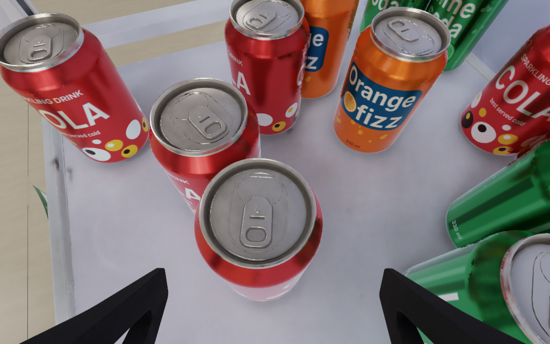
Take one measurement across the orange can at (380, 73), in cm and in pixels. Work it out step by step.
True span ≈ 6.4 cm
Endpoints: (352, 54), (421, 102)
Apparent span = √((421 − 352)² + (102 − 54)²) = 84 px
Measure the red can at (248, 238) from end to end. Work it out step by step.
True span ≈ 6.1 cm
Endpoints: (222, 278), (294, 169)
Apparent span = √((294 − 222)² + (278 − 169)²) = 131 px
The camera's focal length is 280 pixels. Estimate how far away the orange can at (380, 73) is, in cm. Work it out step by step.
Distance = focal length × true span ÷ apparent span = 280 × 6.4 ÷ 84 = 21.3 cm
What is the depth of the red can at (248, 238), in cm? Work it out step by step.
Distance = focal length × true span ÷ apparent span = 280 × 6.1 ÷ 131 = 13.0 cm
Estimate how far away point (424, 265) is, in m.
0.19
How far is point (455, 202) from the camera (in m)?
0.24
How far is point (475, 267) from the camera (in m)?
0.13
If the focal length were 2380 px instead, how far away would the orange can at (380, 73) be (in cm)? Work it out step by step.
Distance = focal length × true span ÷ apparent span = 2380 × 6.4 ÷ 84 = 181.3 cm
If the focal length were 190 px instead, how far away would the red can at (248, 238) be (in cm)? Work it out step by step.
Distance = focal length × true span ÷ apparent span = 190 × 6.1 ÷ 131 = 8.8 cm
